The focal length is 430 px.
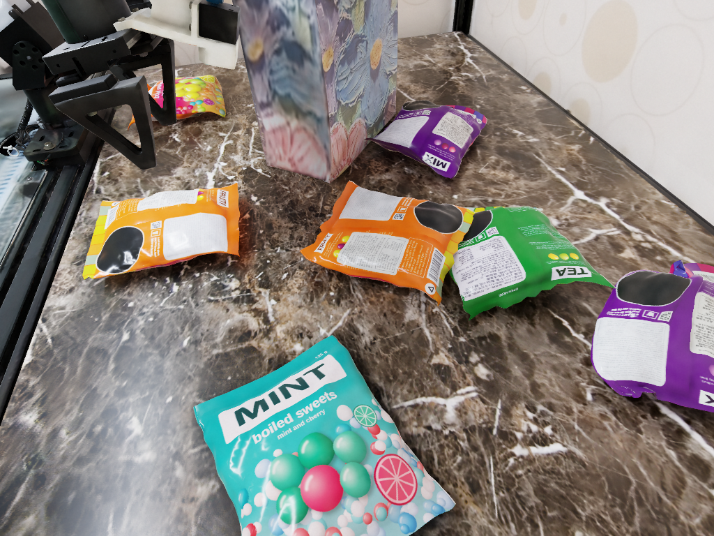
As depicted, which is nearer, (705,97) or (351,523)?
(351,523)

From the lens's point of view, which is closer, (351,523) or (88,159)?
(351,523)

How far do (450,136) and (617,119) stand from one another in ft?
0.87

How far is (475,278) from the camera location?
38.6cm

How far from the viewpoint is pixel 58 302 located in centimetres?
43.5

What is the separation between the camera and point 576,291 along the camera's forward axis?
419 millimetres

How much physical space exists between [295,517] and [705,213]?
1.881 feet

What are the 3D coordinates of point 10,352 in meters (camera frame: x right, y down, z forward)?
(-0.326, 0.079, 0.404)

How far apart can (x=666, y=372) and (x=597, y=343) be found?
4.7 centimetres

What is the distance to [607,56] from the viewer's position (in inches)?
24.59

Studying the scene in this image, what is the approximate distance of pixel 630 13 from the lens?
0.57 m

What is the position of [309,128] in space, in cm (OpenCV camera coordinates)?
(-5.8, -17.0, 52.3)

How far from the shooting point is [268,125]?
21.68 inches

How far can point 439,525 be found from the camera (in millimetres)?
284

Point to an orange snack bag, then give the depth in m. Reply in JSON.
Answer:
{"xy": [139, 227], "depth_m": 0.454}

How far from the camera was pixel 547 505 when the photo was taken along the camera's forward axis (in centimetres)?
29.0

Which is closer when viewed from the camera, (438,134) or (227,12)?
(227,12)

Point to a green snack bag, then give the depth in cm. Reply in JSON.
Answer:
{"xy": [526, 251], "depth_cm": 38.7}

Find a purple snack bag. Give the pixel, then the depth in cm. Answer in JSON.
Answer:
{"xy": [442, 127], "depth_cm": 57.6}

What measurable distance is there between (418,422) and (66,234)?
45.8 centimetres
